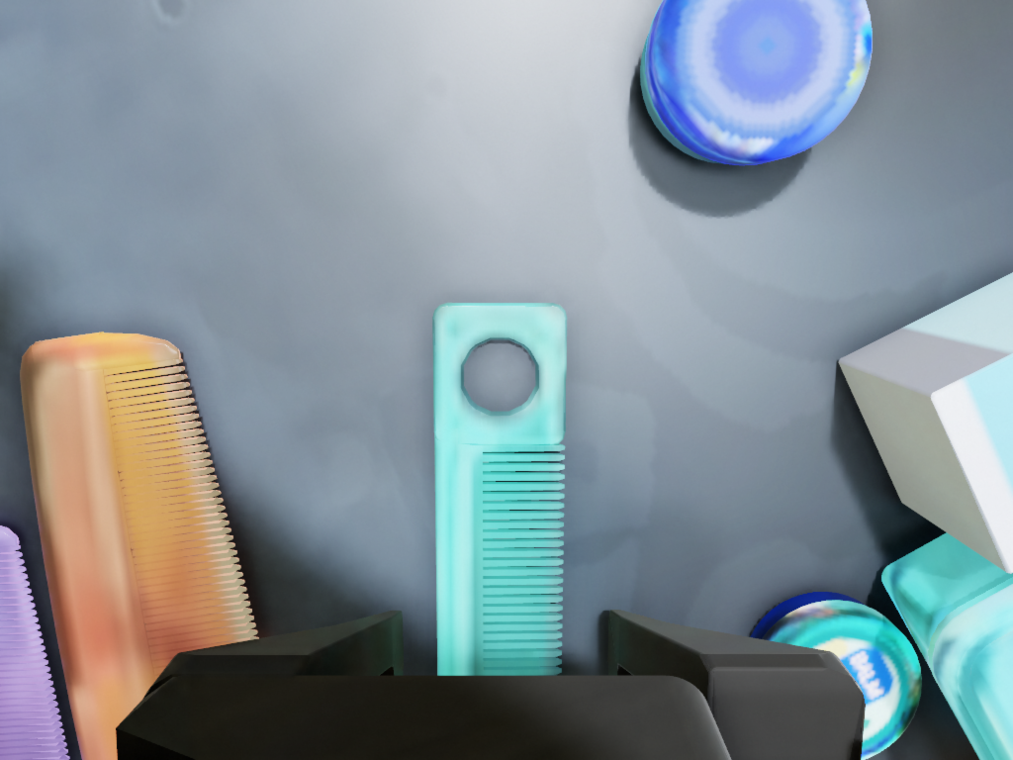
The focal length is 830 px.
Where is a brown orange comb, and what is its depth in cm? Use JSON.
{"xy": [118, 613], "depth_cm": 18.4}
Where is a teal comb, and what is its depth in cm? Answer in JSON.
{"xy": [468, 595], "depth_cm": 18.6}
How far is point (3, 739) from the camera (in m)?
0.190
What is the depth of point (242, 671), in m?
0.105
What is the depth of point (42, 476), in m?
0.177
